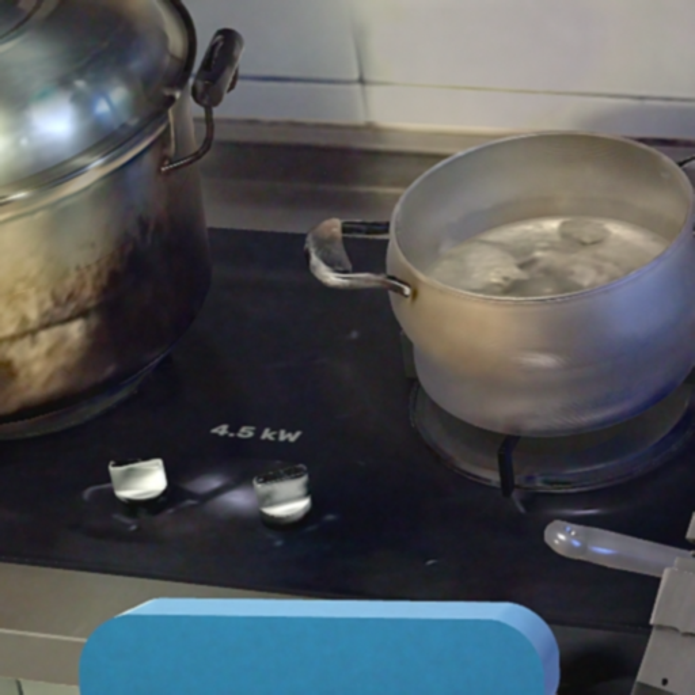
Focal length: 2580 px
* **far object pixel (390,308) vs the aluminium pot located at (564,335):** pixel (390,308)
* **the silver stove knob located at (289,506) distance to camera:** 1.7 metres
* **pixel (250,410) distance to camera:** 1.9 metres
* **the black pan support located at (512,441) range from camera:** 1.7 metres
